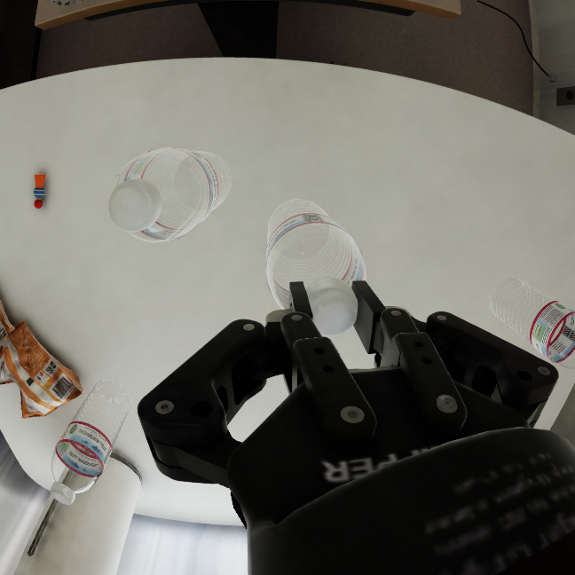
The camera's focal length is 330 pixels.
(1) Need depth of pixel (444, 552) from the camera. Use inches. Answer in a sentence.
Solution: The distance between the lens and pixel (444, 552) is 1.0 inches.
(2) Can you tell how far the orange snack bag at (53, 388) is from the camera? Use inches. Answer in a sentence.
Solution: Measured from the camera, the orange snack bag at (53, 388) is 15.1 inches away.
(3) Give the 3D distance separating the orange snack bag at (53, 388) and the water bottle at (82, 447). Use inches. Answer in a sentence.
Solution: The orange snack bag at (53, 388) and the water bottle at (82, 447) sit about 5.6 inches from each other.
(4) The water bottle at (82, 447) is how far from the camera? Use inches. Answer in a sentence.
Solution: The water bottle at (82, 447) appears at a camera distance of 11.6 inches.
